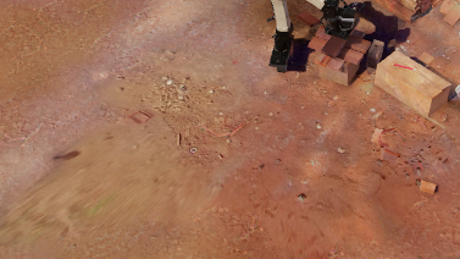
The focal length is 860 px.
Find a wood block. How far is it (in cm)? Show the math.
Position in the image: (377, 48)
Opposite edges: (370, 66), (379, 41)
Apparent size = √((379 - 370)² + (66 - 41)²) = 27 px
Physical size ≈ 12.9 cm
Depth = focal length × physical size / apparent size = 860 × 12.9 / 27 = 410.9 cm
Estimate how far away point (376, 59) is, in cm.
404.0
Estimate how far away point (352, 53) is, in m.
3.913
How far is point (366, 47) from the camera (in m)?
3.933
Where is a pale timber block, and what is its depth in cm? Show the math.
Position in the image: (430, 97)
Opposite edges: (379, 63), (444, 103)
Apparent size = √((444 - 379)² + (103 - 63)²) = 76 px
Physical size ≈ 34.2 cm
Depth = focal length × physical size / apparent size = 860 × 34.2 / 76 = 387.0 cm
